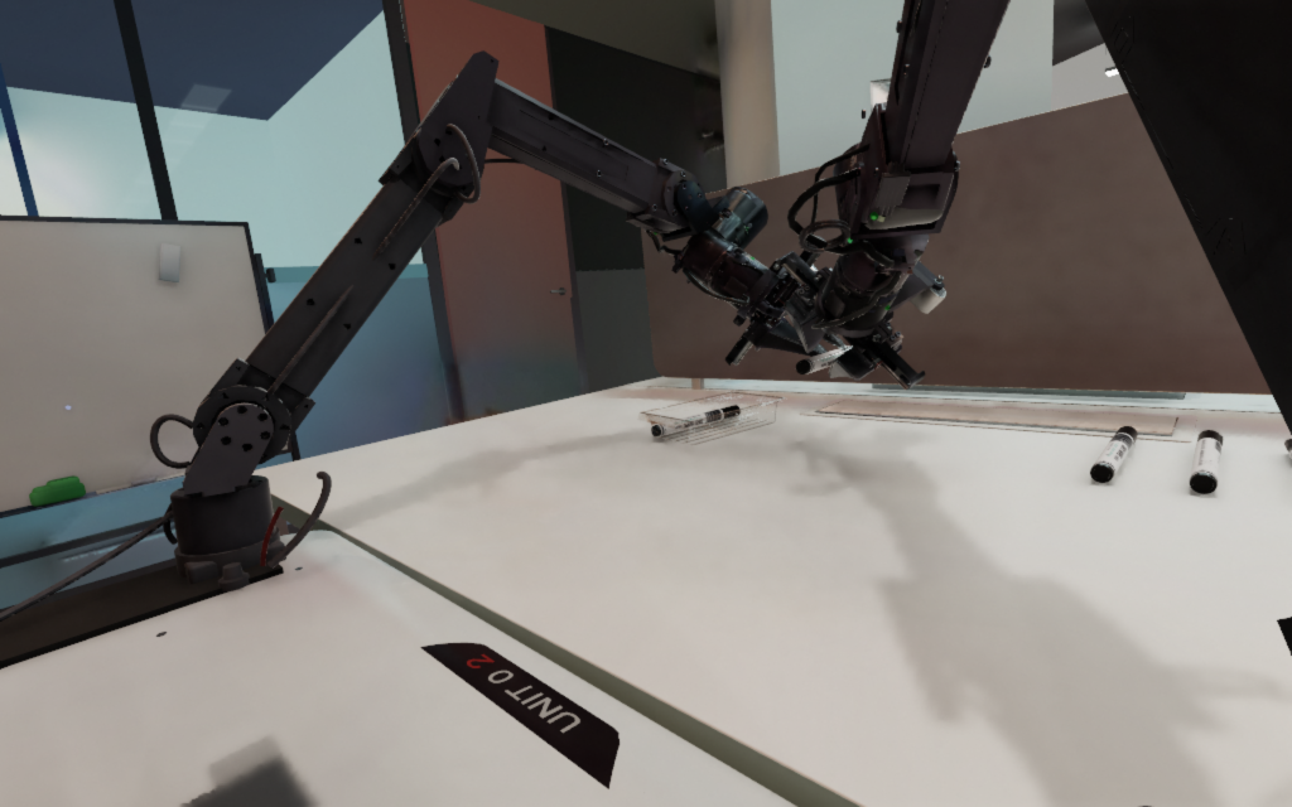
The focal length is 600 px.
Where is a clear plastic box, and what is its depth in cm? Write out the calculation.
Position in the image: (747, 414)
Endpoints: (653, 431), (788, 400)
Span in the image = √((788 - 653)² + (431 - 400)²) = 139 px
Physical span ≈ 17.7 cm
Distance = focal length × physical span / span in the image = 600 × 17.7 / 139 = 76.4 cm
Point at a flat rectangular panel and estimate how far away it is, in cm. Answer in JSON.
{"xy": [974, 416], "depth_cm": 71.2}
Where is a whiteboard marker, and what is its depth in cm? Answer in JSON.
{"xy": [1205, 453], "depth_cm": 46.7}
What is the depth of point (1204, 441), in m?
0.495
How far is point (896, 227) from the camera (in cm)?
43.4
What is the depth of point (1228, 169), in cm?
10.7
